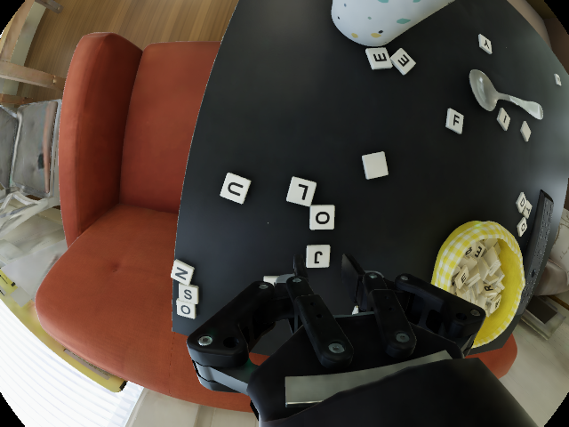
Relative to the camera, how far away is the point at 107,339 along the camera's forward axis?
286mm

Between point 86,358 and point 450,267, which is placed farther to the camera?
point 86,358

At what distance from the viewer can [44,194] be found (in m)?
0.589

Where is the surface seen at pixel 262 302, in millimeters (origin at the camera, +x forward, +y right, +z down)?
(107, -11, 43)

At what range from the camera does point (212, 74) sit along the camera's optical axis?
0.153m

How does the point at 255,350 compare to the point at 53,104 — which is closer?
the point at 255,350

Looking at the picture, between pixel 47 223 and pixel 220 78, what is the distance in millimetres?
1515

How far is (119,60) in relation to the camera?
17.03 inches

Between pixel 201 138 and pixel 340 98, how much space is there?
11.2cm

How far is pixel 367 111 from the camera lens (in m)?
0.162

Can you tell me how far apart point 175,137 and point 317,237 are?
0.564 metres

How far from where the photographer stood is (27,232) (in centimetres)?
67.1

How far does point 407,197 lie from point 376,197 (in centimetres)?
3.0

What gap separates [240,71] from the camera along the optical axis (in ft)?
0.504

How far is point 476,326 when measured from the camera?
7.0cm

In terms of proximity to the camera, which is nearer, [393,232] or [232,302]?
[232,302]

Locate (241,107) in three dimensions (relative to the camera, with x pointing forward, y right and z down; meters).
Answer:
(0.160, -0.033, -0.080)
